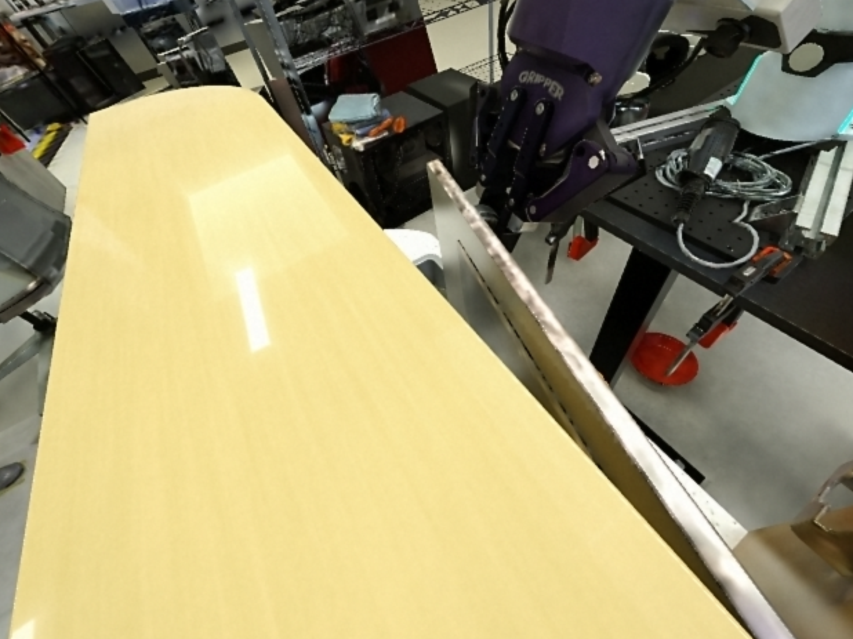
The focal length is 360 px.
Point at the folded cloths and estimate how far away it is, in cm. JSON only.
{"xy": [352, 115], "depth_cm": 133.3}
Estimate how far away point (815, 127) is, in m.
0.528
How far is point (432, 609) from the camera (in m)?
0.087
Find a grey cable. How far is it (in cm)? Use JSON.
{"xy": [734, 156], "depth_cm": 57.0}
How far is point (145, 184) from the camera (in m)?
0.252
